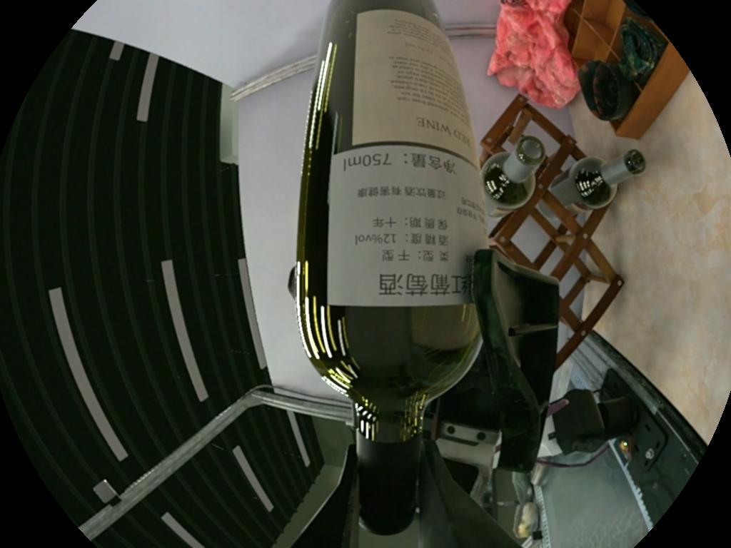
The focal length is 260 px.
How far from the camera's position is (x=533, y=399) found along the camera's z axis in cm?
8.3

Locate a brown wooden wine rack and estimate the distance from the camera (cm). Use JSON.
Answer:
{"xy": [567, 318], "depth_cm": 32.7}

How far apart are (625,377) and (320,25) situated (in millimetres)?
922

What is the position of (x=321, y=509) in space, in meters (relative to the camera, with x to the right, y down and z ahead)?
(-0.015, 0.083, 0.066)

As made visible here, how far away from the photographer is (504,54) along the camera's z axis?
36.8 centimetres

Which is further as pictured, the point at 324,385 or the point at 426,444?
the point at 324,385

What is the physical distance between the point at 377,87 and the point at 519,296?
0.321 ft

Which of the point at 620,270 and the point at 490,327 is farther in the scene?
the point at 620,270

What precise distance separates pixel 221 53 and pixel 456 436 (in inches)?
32.91

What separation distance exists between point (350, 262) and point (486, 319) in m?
0.040

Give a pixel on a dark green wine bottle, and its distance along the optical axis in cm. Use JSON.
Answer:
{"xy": [501, 190], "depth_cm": 27.8}

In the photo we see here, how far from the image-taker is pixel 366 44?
0.243 feet

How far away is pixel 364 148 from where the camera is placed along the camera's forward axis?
71mm

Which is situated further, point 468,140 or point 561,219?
point 561,219

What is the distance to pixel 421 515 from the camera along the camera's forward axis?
0.272 feet

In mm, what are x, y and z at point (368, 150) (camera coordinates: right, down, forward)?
(1, -35, 70)

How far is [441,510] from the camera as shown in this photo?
6.6cm

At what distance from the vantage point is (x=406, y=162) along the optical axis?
0.069m

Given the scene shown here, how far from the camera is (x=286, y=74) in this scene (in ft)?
1.855
